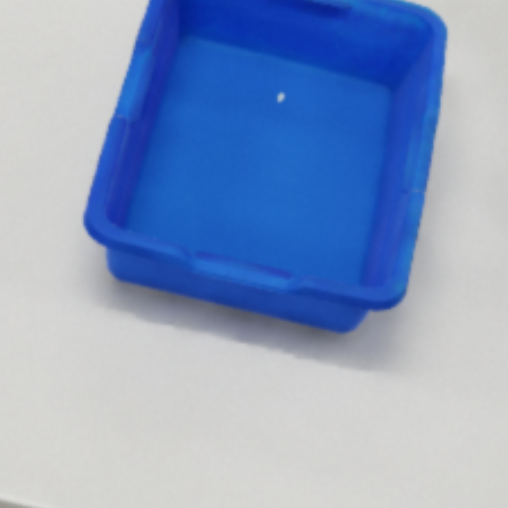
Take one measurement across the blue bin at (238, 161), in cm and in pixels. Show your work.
True span: about 24.3 cm
Edges: (117, 104), (428, 179)
Span in pixels = sqrt((428 - 117)^2 + (179 - 104)^2) = 320 px
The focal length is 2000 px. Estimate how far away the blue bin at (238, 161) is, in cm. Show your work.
Depth = focal length * true span / span in pixels = 2000 * 24.3 / 320 = 151.9 cm
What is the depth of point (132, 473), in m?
1.38
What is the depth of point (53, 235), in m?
1.50
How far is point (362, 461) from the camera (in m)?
1.43
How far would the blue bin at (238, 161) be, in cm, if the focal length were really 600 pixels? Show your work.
Depth = focal length * true span / span in pixels = 600 * 24.3 / 320 = 45.6 cm
